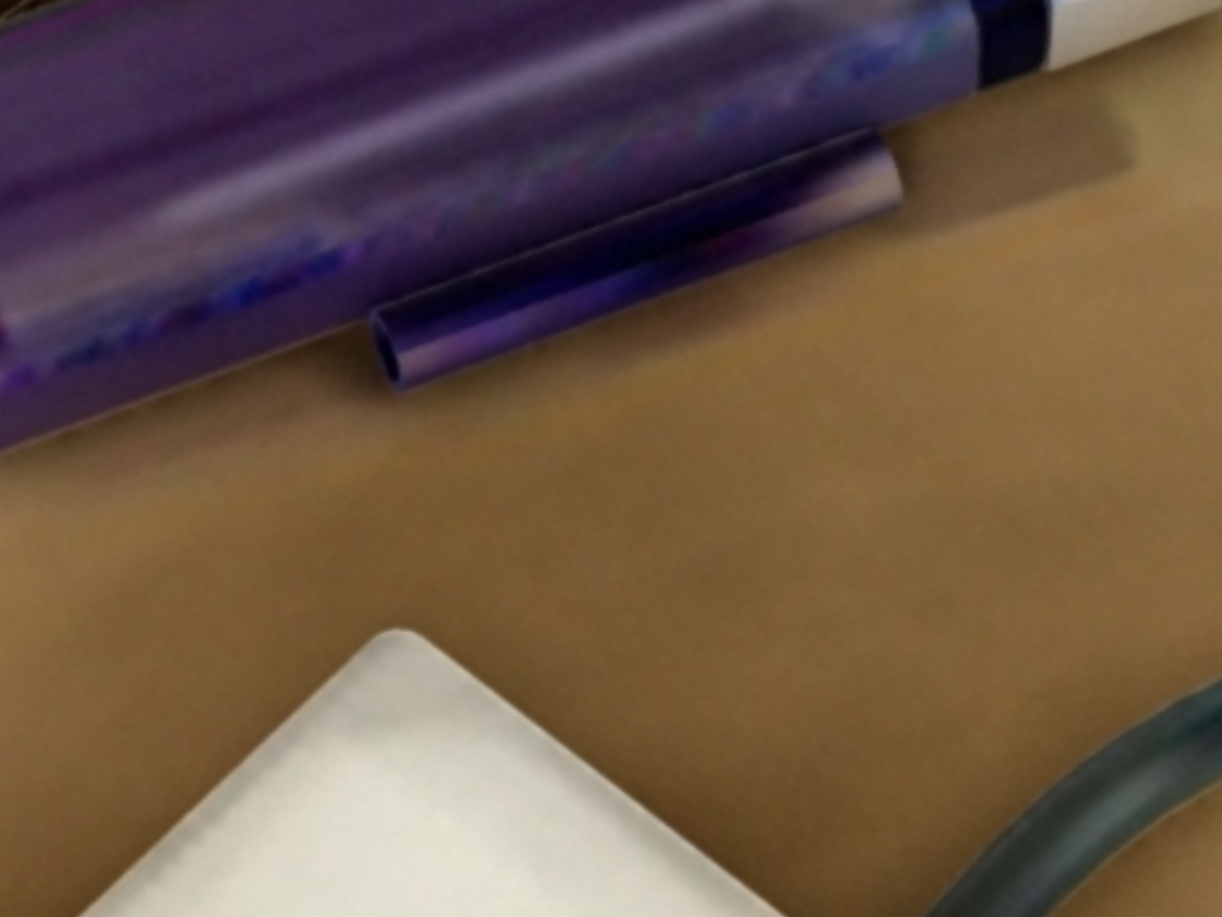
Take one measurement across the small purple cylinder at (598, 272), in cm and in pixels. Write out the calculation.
Physical size: about 3.4 cm
Opposite edges: (379, 354), (895, 163)
Apparent size = sqrt((895 - 379)^2 + (354 - 163)^2) = 550 px
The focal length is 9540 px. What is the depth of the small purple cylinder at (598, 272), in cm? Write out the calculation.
Distance = focal length * physical size / apparent size = 9540 * 3.4 / 550 = 59.0 cm
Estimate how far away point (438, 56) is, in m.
0.578
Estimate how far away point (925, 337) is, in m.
0.583
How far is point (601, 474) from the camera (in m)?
0.578
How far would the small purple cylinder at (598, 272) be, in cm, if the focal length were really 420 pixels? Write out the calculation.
Distance = focal length * physical size / apparent size = 420 * 3.4 / 550 = 2.6 cm
